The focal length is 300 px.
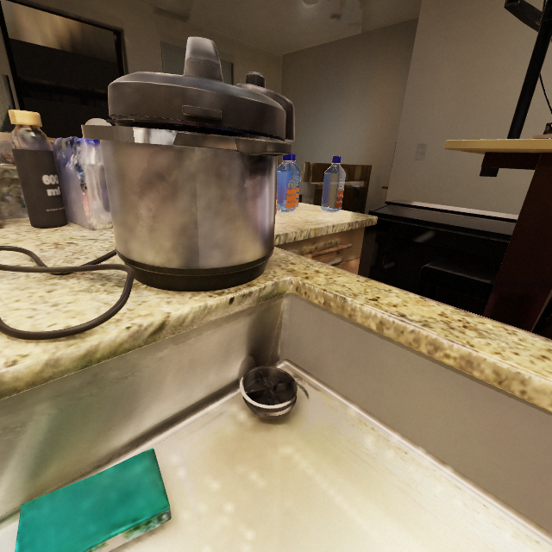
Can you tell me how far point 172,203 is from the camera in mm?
331

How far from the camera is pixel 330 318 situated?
0.424 metres

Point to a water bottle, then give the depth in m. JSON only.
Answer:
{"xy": [335, 203], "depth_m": 1.037}

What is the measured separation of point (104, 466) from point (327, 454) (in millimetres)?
250

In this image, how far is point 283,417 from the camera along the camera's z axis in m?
0.391

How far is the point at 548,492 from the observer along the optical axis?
10.80 inches

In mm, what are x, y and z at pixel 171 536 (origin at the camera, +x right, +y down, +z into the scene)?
(-96, 239, 273)

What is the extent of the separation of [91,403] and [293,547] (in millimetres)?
238

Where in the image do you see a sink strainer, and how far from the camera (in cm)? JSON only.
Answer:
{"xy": [269, 384], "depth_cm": 41.5}

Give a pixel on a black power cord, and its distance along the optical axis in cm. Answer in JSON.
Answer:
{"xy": [128, 290], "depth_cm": 32.6}

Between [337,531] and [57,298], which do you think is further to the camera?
[57,298]

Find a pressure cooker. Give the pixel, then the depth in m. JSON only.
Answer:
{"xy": [203, 202], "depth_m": 0.336}

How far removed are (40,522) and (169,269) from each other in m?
0.253

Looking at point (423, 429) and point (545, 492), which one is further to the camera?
point (423, 429)

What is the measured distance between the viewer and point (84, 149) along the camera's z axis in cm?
60.2

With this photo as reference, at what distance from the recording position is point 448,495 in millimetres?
316

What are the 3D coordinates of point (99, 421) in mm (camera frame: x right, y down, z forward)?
(-186, 153, 313)

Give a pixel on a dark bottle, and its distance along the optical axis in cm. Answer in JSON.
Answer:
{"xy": [30, 140], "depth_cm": 59.0}

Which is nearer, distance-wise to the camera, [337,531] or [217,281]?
[337,531]

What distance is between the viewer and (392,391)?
0.374 m

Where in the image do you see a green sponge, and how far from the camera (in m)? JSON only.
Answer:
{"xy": [110, 506], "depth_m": 0.268}

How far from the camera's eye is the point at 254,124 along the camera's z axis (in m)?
0.333

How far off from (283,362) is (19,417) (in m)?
0.340
